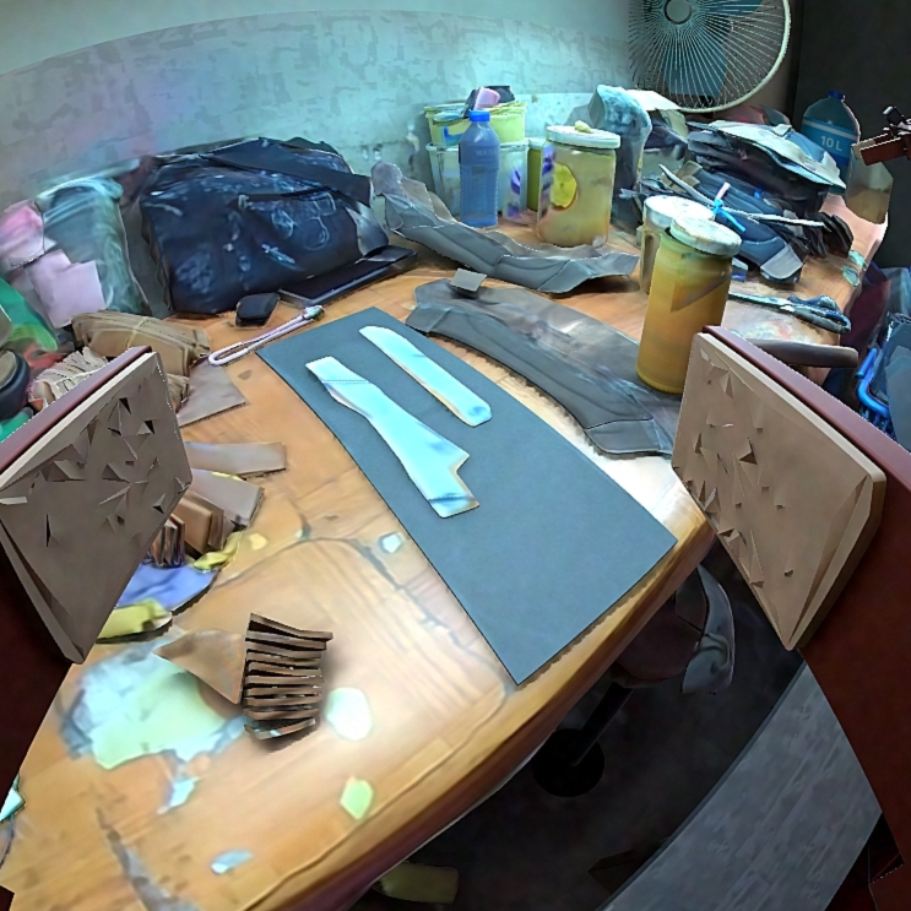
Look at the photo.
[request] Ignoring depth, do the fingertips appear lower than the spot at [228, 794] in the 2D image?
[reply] No
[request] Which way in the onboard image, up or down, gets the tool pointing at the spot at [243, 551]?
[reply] Down
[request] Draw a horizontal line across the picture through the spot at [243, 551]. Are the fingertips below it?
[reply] No
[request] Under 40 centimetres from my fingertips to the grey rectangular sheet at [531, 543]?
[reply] Yes
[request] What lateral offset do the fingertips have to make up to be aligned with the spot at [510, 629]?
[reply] 4.0 centimetres right
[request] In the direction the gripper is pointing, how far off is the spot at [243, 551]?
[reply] 16.6 centimetres
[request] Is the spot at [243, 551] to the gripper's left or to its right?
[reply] Left
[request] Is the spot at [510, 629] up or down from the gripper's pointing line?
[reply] Down
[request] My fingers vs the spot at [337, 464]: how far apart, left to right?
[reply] 6.7 centimetres left
